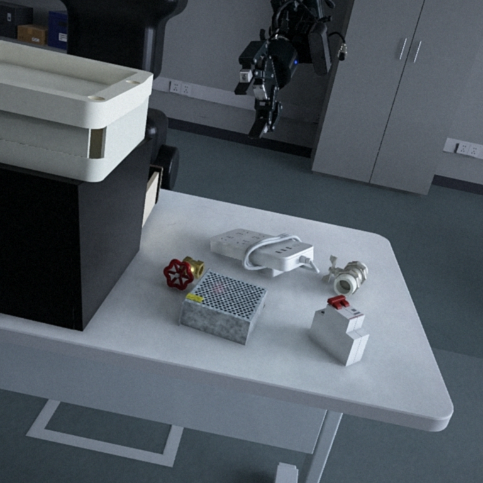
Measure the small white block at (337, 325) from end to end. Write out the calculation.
Actual span ≈ 8.4 cm
Edge pixels: (318, 310), (364, 347)
Span in pixels = sqrt((364 - 318)^2 + (347 - 310)^2) = 59 px
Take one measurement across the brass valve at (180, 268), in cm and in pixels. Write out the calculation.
Actual span ≈ 4.7 cm
Edge pixels: (171, 259), (193, 281)
Span in pixels = sqrt((193 - 171)^2 + (281 - 259)^2) = 31 px
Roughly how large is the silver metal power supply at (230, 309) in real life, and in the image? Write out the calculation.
Actual span ≈ 10.9 cm
Edge pixels: (187, 294), (257, 319)
Span in pixels = sqrt((257 - 187)^2 + (319 - 294)^2) = 74 px
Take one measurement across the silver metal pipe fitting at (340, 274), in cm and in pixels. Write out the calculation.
Actual span ≈ 6.5 cm
Edge pixels: (328, 270), (362, 283)
Span in pixels = sqrt((362 - 328)^2 + (283 - 270)^2) = 36 px
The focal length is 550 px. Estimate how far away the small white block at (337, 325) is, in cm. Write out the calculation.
Depth = focal length * actual span / span in pixels = 550 * 8.4 / 59 = 78.3 cm
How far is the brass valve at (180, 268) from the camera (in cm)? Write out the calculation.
Depth = focal length * actual span / span in pixels = 550 * 4.7 / 31 = 83.4 cm
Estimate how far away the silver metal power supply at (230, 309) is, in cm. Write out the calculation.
Depth = focal length * actual span / span in pixels = 550 * 10.9 / 74 = 81.0 cm
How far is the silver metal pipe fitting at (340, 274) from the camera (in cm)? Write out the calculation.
Depth = focal length * actual span / span in pixels = 550 * 6.5 / 36 = 99.3 cm
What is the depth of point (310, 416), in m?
1.054
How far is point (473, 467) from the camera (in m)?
1.689
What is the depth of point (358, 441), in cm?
169.6
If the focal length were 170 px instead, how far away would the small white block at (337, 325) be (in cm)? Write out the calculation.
Depth = focal length * actual span / span in pixels = 170 * 8.4 / 59 = 24.2 cm
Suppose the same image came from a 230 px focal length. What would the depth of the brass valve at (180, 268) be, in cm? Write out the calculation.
Depth = focal length * actual span / span in pixels = 230 * 4.7 / 31 = 34.9 cm
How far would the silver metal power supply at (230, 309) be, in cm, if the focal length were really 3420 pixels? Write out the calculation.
Depth = focal length * actual span / span in pixels = 3420 * 10.9 / 74 = 503.8 cm
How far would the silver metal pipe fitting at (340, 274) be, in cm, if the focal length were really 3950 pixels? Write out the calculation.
Depth = focal length * actual span / span in pixels = 3950 * 6.5 / 36 = 713.2 cm
